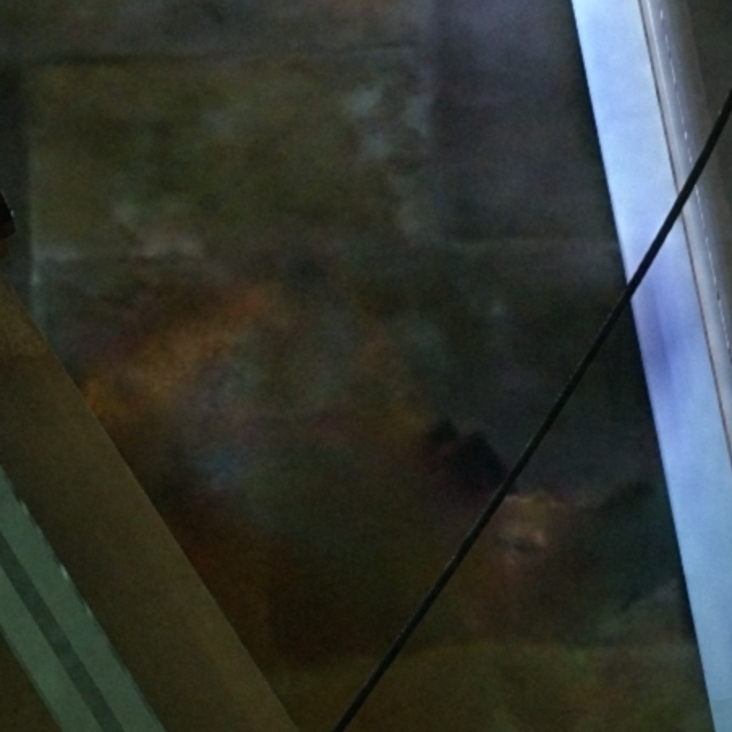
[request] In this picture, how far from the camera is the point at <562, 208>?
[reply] Roughly 7 feet
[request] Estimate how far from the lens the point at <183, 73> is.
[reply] Roughly 7 feet
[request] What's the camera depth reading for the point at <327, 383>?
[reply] Roughly 7 feet
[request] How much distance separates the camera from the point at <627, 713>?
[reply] Roughly 7 feet
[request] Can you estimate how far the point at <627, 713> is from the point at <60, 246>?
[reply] Roughly 2 feet
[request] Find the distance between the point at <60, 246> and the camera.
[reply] Roughly 7 feet
